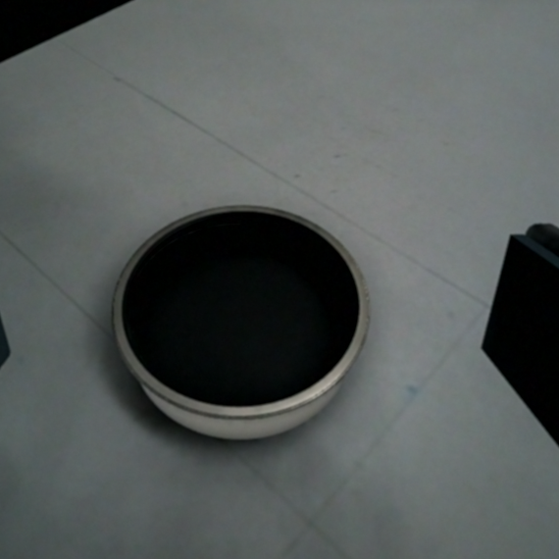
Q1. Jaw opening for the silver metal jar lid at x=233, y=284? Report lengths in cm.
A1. 7.3 cm

